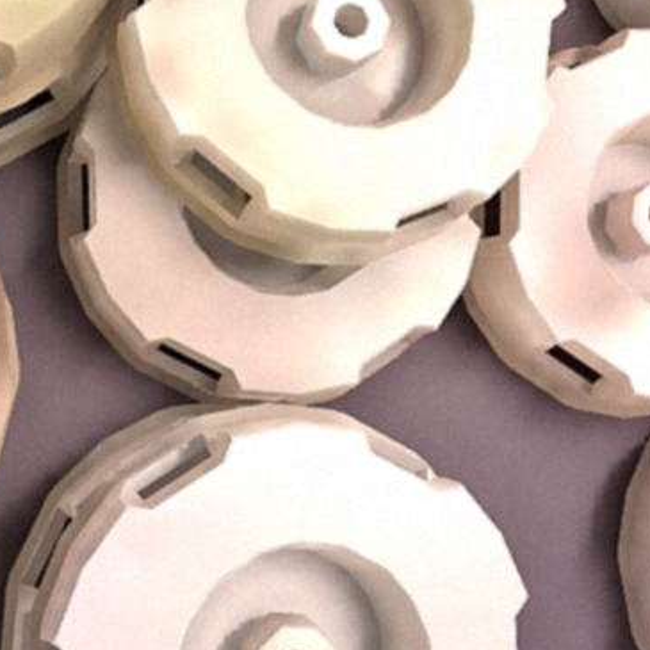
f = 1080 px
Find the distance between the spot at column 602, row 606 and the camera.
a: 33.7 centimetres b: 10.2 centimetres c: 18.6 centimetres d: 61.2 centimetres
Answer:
c
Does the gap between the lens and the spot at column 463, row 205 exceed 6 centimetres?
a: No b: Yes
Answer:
b
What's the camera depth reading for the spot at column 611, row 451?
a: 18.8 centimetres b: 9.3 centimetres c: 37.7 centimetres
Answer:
a
